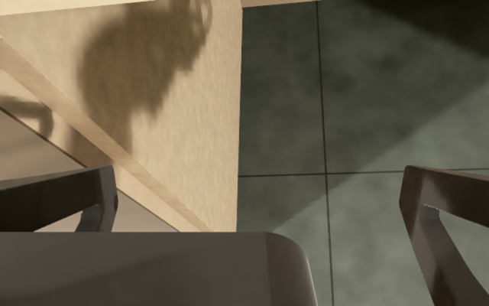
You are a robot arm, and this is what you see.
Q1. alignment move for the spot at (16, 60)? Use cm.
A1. 12.7 centimeters to the left / 1.6 centimeters up.

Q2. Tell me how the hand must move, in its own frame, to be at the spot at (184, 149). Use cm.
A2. 7.7 centimeters to the left / 14.2 centimeters down / 34.8 centimeters forward.

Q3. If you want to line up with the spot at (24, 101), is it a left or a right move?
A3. Left.

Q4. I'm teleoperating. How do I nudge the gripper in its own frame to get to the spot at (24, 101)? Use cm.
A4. 13.7 centimeters to the left / 1.3 centimeters down / 12.8 centimeters forward.

